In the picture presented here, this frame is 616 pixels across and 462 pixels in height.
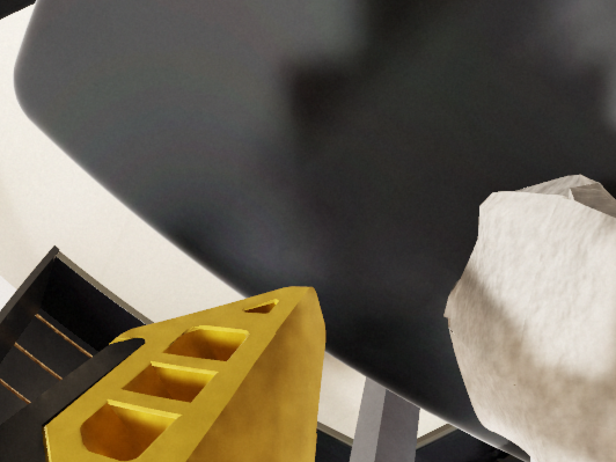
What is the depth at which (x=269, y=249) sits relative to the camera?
242 millimetres

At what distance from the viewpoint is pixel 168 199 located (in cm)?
24.2

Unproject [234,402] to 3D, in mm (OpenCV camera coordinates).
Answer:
(-10, 21, 65)

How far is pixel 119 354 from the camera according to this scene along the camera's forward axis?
7.6 cm

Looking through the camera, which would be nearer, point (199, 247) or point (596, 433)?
point (596, 433)

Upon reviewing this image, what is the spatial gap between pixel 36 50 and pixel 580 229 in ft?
0.757

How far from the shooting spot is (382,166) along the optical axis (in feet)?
0.651

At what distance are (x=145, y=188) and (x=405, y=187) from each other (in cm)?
12.1

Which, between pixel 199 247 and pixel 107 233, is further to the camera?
pixel 107 233

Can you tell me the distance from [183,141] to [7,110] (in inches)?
34.23

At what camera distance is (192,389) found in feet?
0.245

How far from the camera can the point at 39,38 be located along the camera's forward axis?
0.210 metres

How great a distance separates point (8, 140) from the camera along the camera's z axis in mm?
936

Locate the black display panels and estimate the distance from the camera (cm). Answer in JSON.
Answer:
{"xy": [23, 301], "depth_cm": 101.8}

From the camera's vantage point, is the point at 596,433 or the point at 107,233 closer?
the point at 596,433

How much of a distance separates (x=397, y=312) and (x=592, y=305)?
15.6 centimetres

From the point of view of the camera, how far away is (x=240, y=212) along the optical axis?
9.19 inches

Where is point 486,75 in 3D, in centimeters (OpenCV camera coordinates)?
(5.9, -5.2, 16.5)
